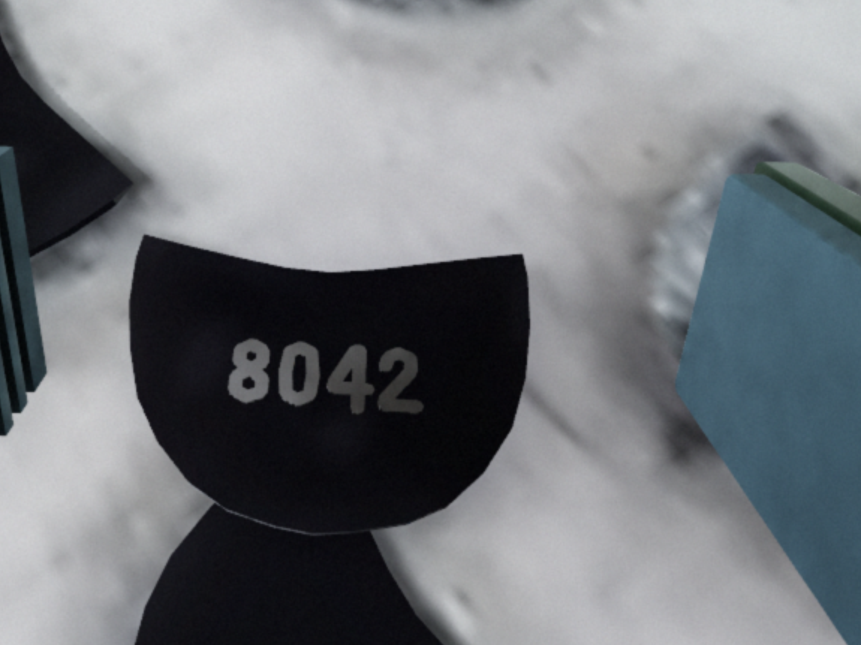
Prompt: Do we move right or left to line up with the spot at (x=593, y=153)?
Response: right

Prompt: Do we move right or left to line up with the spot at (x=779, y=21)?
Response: right

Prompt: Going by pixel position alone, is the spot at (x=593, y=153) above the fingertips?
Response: yes

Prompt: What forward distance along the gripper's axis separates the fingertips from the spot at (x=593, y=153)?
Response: 4.8 cm

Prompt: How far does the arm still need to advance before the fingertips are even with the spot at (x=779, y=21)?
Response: 6.5 cm

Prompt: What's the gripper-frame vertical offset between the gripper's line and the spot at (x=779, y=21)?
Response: up by 1.6 cm

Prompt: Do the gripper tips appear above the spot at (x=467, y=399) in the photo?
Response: yes

